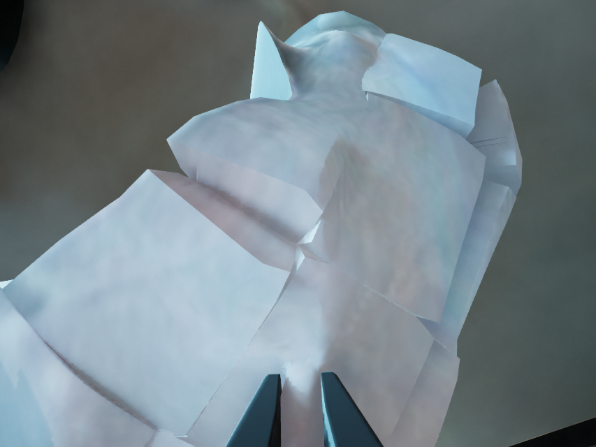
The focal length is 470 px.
Of the two, the spot at [353, 30] and the spot at [207, 221], which is closest to the camera?
=> the spot at [207, 221]
What depth would a depth sensor at the camera report for the spot at [316, 443] (cm)?
=> approximately 9.4 centimetres
Tell me how far into the scene the spot at [151, 343] sits, measured from the camera. (in cm)
=> approximately 11.5 centimetres
How far is the spot at [390, 293] located from the spot at [207, 221] (cm)?
=> approximately 4.9 centimetres
I want to know how far the spot at [390, 293] is from the camera. (in cm)
=> approximately 11.9 centimetres
How far does the spot at [249, 131] lie from the point of view of this shot (cm)?
=> approximately 12.2 centimetres
